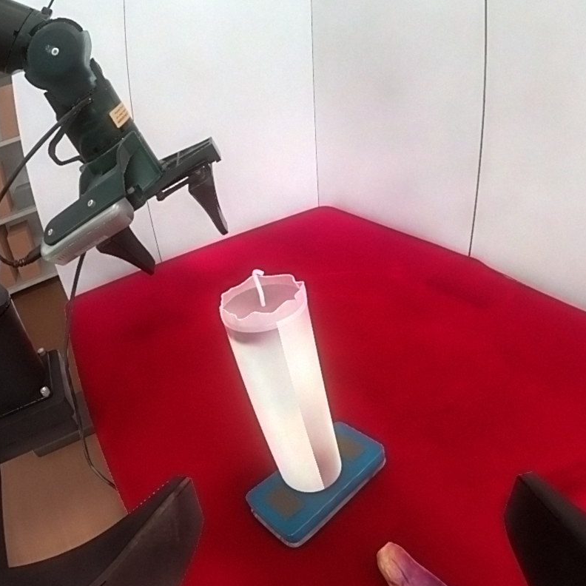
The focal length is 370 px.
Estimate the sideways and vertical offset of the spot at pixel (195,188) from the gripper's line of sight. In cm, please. 14 cm left, 10 cm up.
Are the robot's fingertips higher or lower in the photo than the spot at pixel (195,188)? Lower.
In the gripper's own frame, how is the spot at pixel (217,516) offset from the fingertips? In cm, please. 11 cm left, 16 cm down, 12 cm forward.
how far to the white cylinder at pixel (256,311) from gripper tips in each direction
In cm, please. 5 cm left, 3 cm up, 11 cm forward.
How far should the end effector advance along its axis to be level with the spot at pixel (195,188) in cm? 23 cm.
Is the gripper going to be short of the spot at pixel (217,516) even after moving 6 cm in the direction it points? Yes.
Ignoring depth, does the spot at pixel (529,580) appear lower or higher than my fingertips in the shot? Lower.
